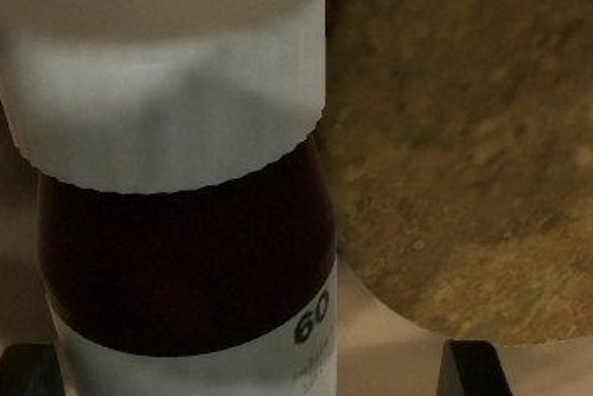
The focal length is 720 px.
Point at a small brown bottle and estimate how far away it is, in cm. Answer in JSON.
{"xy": [201, 37], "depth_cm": 7.8}
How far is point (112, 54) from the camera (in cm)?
7.6
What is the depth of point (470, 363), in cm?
10.7
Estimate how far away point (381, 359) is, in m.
0.202
